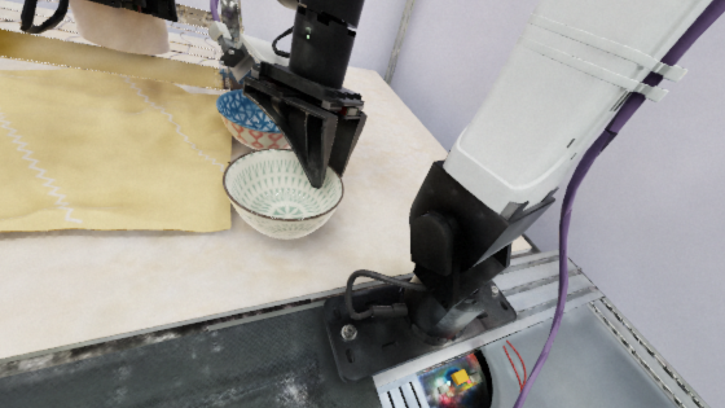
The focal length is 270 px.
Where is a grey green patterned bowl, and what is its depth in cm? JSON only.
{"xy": [256, 192], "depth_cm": 30.8}
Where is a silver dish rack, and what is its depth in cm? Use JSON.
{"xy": [115, 62], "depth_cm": 33.5}
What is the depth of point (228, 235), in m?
0.283
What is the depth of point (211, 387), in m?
0.193
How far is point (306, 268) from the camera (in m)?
0.282
